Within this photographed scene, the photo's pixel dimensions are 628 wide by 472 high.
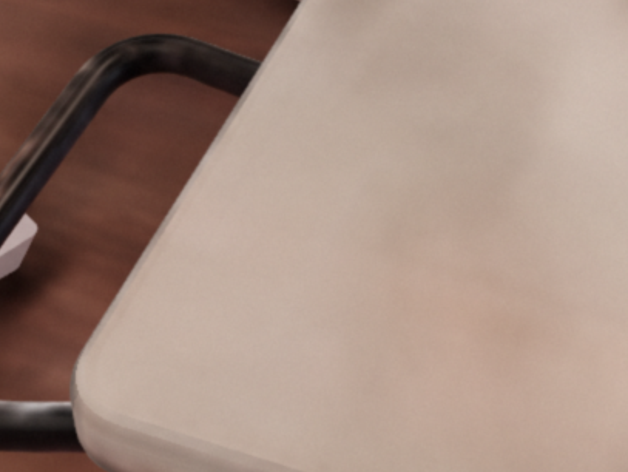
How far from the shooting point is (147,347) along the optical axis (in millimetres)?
176

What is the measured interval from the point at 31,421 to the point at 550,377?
0.308ft

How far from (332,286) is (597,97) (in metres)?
0.045

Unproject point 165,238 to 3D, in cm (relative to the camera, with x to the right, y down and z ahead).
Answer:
(-1.7, 0.0, 18.8)

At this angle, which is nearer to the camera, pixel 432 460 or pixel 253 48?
pixel 432 460

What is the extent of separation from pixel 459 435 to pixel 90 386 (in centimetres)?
3.8

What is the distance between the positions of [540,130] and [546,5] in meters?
0.024

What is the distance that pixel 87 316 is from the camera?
316 mm

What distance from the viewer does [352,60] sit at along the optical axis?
0.686 ft

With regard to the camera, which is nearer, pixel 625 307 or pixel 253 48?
pixel 625 307

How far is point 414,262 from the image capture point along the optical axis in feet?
0.605

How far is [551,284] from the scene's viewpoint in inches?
7.17

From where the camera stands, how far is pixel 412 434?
0.551 feet

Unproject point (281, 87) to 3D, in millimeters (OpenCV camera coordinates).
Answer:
(-4, -19, 206)

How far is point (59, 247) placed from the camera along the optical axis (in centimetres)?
32.9

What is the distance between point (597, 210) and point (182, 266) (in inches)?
1.87

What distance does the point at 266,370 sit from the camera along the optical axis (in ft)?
0.570

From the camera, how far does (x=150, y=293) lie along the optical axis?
182mm

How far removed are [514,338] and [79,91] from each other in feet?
0.462

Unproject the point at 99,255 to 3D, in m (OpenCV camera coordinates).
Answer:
(-0.043, 0.004, 0.327)
